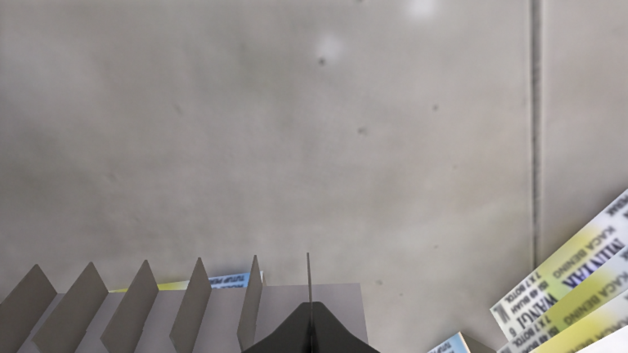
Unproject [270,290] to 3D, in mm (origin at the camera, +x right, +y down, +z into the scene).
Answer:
(-16, 43, 122)

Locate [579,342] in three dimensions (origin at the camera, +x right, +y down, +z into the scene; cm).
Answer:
(13.2, 8.3, 16.3)

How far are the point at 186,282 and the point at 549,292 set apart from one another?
23.6 centimetres

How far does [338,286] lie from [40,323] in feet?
0.349

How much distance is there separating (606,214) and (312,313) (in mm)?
216

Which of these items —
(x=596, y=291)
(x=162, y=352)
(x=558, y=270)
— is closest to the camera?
(x=162, y=352)

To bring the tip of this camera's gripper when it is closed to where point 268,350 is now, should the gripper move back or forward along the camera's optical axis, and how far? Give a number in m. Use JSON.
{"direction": "back", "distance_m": 0.044}

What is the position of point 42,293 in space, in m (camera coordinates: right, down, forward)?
(-0.098, 0.042, 0.118)

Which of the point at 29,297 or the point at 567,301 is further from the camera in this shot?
the point at 567,301

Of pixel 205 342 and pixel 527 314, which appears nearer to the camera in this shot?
pixel 205 342

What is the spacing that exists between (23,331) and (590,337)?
23.9 cm

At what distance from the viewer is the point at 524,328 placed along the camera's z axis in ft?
0.727

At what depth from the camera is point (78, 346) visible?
0.356 feet

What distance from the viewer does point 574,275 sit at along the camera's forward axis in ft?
0.675

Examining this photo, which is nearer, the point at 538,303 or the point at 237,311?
the point at 237,311

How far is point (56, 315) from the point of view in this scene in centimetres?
10.0

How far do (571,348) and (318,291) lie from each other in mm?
142

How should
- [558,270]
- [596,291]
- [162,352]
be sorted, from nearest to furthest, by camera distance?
[162,352] → [596,291] → [558,270]

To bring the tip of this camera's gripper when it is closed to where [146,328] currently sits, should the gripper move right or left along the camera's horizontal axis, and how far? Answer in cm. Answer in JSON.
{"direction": "left", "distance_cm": 5.7}

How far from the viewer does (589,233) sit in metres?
0.206

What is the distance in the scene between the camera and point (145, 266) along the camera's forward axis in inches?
4.53

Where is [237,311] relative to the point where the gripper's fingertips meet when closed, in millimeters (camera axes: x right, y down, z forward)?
(-26, 3, 15)

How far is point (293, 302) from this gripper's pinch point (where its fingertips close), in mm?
18

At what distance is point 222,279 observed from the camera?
20.5cm

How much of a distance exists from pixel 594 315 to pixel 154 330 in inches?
7.82

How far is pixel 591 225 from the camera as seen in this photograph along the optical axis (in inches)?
8.14

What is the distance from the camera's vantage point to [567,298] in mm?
196
